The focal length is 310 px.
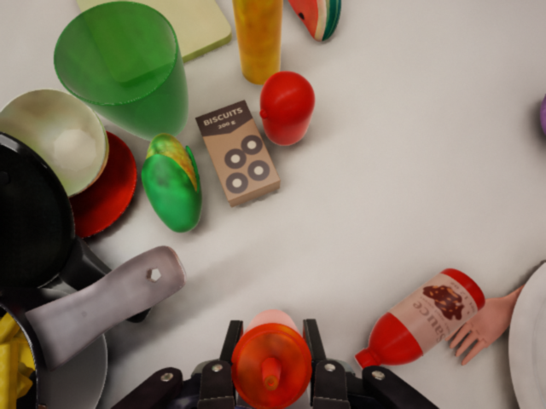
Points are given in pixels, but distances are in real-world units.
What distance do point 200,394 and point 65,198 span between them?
16.5 cm

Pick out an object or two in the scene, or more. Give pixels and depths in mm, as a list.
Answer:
- green cup [141, 77]: 255 mm
- small toy food box [237, 148]: 240 mm
- toy corn [182, 195]: 212 mm
- red toy food [284, 117]: 210 mm
- red sauce bottle [271, 344]: 129 mm
- black saucepan [76, 364]: 175 mm

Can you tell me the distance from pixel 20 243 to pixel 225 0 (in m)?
0.28

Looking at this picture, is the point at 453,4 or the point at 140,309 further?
the point at 453,4

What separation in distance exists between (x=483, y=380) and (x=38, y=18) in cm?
49.0

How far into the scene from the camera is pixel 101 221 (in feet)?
0.78

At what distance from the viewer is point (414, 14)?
0.30 metres

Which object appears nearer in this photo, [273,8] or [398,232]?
[273,8]

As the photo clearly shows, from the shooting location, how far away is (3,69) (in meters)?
0.28

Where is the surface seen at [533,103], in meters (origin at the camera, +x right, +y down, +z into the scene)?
(0.232, -0.090, 0.273)

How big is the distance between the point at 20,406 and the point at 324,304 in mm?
222

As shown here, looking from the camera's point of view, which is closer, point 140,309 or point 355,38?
point 140,309

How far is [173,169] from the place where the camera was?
0.21 metres

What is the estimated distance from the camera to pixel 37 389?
0.467ft

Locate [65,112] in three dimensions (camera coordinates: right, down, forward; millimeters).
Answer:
(-162, -72, 239)

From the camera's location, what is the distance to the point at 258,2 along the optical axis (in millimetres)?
196

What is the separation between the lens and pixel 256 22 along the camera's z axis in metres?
0.21

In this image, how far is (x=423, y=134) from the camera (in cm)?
26.6
